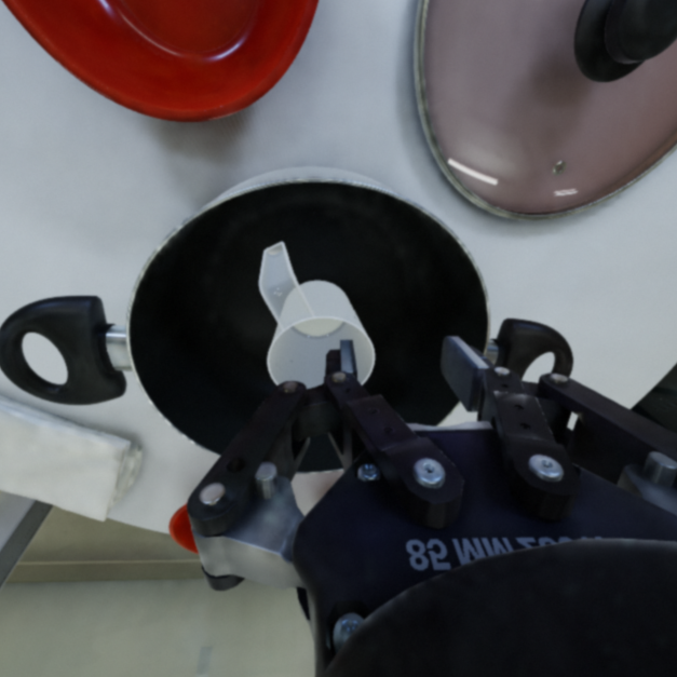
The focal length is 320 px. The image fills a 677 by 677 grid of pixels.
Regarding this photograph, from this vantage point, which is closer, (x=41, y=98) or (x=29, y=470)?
(x=41, y=98)

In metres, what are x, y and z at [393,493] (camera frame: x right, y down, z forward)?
(0.013, 0.036, 0.076)

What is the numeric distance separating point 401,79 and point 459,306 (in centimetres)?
17.1

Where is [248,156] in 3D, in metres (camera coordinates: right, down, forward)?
(-0.068, -0.140, 0.239)

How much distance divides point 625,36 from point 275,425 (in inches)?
10.99

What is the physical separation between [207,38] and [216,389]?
264mm

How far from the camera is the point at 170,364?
25.7 cm

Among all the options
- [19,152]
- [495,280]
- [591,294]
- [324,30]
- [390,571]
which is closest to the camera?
[390,571]

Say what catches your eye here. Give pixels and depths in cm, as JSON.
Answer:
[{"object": "white cloth", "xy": [51, 450], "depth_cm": 35.6}]

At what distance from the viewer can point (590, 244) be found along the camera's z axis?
12.15 inches

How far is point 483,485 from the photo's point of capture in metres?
0.078

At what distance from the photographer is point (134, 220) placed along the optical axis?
256 mm

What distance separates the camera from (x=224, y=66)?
0.202 meters

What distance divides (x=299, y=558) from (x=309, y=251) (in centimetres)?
25.1

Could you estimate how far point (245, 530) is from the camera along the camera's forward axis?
75mm

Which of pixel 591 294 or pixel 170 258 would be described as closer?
pixel 170 258

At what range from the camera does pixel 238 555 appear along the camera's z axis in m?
0.074

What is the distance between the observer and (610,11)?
0.176 meters
